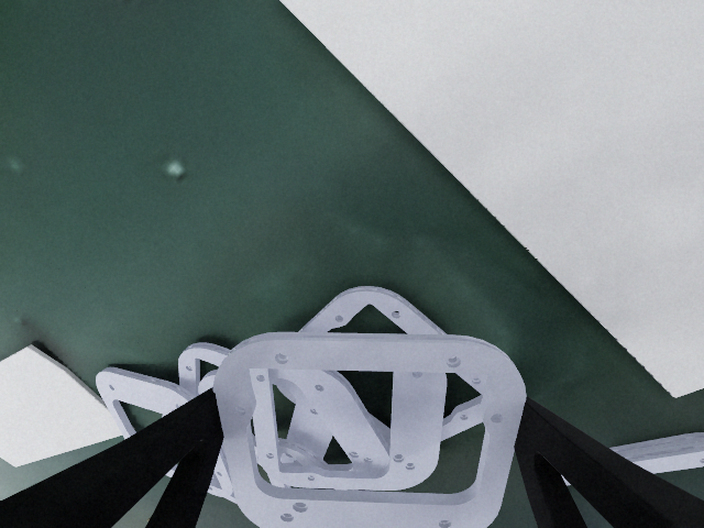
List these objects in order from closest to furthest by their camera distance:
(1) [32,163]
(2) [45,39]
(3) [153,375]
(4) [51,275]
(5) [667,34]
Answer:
(5) [667,34], (2) [45,39], (1) [32,163], (4) [51,275], (3) [153,375]

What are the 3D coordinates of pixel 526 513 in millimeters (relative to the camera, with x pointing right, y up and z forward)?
(96, -137, 189)

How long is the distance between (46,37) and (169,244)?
0.079 m

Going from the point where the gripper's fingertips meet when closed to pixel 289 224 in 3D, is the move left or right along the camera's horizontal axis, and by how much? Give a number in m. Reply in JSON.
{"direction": "left", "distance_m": 0.028}

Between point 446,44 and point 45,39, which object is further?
point 45,39

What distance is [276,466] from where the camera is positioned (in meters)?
0.169

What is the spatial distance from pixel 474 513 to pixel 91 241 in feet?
0.619

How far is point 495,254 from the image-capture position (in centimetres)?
12.0

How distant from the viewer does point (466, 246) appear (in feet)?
0.396

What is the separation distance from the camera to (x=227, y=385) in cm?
9.7

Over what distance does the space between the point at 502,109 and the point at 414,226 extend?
0.044 metres

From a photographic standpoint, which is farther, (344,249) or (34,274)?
(34,274)

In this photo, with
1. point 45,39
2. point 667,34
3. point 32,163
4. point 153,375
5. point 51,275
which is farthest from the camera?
point 153,375

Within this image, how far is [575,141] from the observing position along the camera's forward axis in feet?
0.311

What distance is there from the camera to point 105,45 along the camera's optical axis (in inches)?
4.42

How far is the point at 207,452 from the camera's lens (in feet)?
0.309

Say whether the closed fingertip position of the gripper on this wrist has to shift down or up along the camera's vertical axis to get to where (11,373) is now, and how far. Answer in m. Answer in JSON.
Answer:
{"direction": "down", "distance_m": 0.026}

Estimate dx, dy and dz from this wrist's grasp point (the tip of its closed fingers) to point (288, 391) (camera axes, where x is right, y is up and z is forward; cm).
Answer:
(-3.6, -2.0, 6.7)

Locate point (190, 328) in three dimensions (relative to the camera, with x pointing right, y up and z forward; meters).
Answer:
(-0.080, -0.032, 0.171)

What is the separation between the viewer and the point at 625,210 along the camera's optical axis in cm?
10.1

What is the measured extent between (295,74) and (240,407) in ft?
0.336

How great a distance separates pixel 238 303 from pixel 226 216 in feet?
0.139

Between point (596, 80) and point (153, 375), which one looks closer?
point (596, 80)

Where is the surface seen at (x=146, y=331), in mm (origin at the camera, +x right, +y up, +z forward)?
(-107, -35, 179)

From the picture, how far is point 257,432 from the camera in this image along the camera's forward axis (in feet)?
0.529

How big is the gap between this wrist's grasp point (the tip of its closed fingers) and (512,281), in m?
0.068

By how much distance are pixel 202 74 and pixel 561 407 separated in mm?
188
